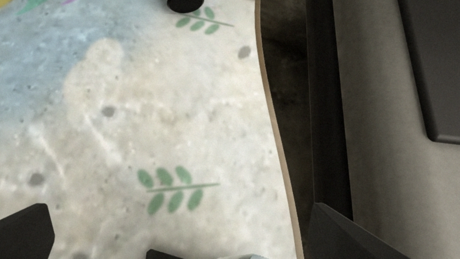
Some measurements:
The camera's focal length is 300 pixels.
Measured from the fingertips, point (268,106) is 5 in away.
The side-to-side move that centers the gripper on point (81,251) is 2 in to the left.
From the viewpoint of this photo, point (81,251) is 6 in away.
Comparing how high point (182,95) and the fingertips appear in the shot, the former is higher.
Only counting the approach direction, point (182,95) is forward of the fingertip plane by 4 in.
